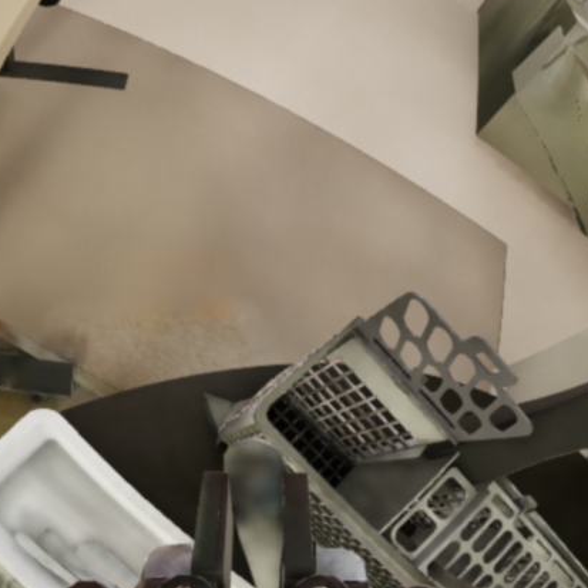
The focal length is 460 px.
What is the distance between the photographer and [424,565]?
0.224 metres

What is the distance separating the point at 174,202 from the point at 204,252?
0.584 ft

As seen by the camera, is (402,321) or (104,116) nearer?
(402,321)

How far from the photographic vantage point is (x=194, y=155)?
136.1 centimetres

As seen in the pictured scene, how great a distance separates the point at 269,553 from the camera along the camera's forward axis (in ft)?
0.419

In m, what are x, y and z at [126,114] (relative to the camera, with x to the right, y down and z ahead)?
(-0.537, -0.574, 1.334)

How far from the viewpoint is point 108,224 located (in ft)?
3.814

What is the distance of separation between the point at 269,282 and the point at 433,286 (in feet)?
1.900

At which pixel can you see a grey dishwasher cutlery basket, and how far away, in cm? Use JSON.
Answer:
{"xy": [424, 464], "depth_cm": 26.1}

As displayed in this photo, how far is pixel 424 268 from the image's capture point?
151.8 centimetres

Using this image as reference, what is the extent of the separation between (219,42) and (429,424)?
1.812 metres

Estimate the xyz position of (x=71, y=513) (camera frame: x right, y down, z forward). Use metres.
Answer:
(-0.155, 0.158, 0.276)

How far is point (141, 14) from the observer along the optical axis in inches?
61.98

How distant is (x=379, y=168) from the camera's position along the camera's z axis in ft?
5.405

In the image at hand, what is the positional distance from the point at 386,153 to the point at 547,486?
1.478 meters

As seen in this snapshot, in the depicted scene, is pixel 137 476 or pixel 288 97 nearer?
pixel 137 476

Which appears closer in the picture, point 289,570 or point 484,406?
point 289,570

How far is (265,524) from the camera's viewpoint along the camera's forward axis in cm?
12.4
